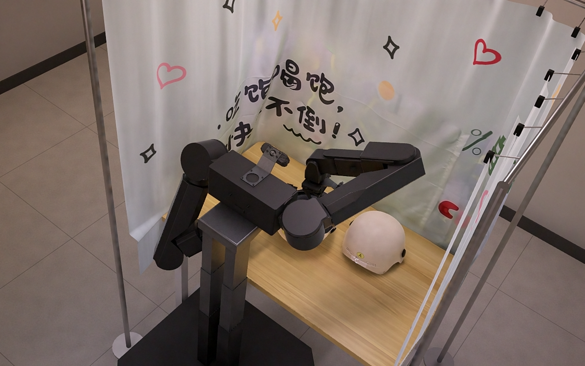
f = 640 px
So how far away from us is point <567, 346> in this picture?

Point <567, 346> sits about 10.0 feet away.

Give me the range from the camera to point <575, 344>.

Approximately 10.1 feet.

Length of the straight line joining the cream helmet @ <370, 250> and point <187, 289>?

approx 2.9 feet

